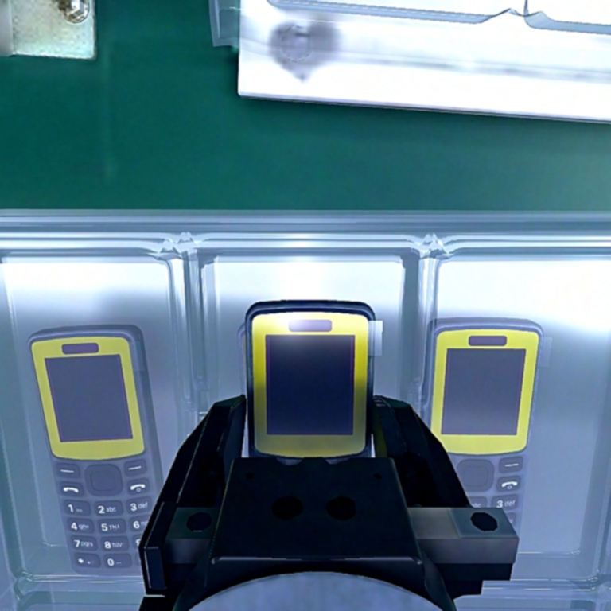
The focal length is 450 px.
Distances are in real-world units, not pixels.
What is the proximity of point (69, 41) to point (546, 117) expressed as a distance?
0.620 feet

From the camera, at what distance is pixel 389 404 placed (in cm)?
15.5

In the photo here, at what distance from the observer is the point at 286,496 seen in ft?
0.281

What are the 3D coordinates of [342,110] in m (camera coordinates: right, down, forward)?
(0.015, -0.079, 0.182)

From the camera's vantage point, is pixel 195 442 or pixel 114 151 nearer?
pixel 195 442

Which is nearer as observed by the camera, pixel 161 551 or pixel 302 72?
pixel 161 551

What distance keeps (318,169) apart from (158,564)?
0.493 ft

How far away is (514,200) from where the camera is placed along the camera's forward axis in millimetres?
188

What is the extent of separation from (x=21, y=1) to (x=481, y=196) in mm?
198

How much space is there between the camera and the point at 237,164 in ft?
0.614

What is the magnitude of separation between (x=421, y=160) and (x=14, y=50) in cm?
16.8

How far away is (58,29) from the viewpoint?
17.5 cm

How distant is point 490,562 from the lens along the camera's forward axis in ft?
0.302

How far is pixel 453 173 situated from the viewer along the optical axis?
0.612ft

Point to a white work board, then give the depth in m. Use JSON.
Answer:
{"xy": [462, 87], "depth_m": 0.167}

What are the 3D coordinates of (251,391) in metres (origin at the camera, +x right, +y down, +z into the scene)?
(-0.020, 0.032, 0.167)

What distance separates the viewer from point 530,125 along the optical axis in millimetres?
182

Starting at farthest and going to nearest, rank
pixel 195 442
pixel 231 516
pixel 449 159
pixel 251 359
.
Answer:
pixel 449 159
pixel 251 359
pixel 195 442
pixel 231 516
